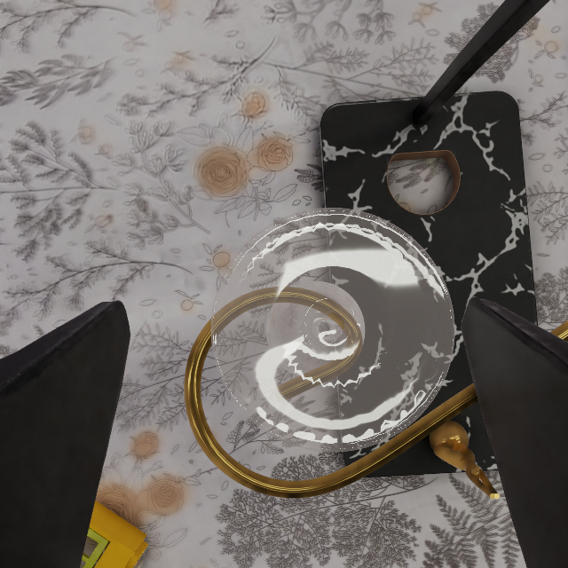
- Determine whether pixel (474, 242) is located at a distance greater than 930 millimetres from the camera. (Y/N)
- N
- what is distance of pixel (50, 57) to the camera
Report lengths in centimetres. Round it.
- approx. 45 centimetres
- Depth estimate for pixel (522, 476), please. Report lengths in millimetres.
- approx. 120 millimetres
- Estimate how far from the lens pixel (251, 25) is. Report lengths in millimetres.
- approx. 443 millimetres
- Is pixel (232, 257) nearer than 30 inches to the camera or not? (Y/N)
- Y
